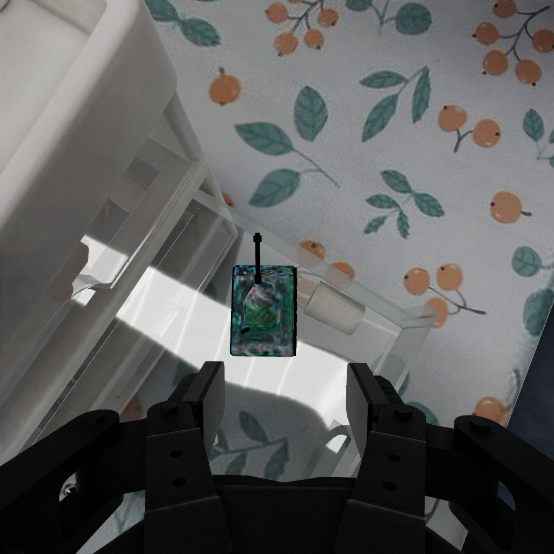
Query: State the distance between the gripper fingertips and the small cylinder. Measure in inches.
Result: 2.4 inches in a straight line.
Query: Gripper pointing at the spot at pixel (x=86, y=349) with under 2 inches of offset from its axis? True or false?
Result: false
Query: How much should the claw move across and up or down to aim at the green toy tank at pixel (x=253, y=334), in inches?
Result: It needs 0.7 inches to the left and 0.2 inches up.
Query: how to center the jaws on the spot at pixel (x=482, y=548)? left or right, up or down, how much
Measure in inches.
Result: Needs 8.5 inches to the right and 11.5 inches down to point at the spot at pixel (x=482, y=548).
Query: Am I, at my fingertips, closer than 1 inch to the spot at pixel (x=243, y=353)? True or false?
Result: false
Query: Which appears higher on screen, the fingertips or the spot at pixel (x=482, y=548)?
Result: In the image, the fingertips appear higher than the spot at pixel (x=482, y=548).
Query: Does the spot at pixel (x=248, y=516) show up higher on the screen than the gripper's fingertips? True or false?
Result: False.
